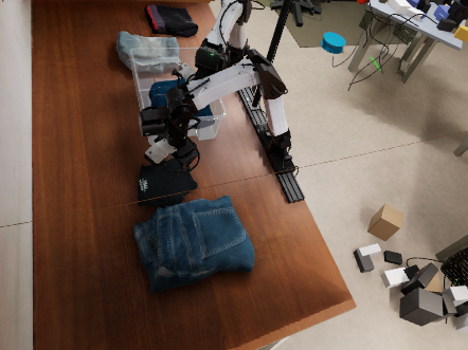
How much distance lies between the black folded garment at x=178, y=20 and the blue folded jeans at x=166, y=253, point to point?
1.16 meters

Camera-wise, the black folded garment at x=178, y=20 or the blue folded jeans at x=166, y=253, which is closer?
the blue folded jeans

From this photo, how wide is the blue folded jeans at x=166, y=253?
0.30 meters

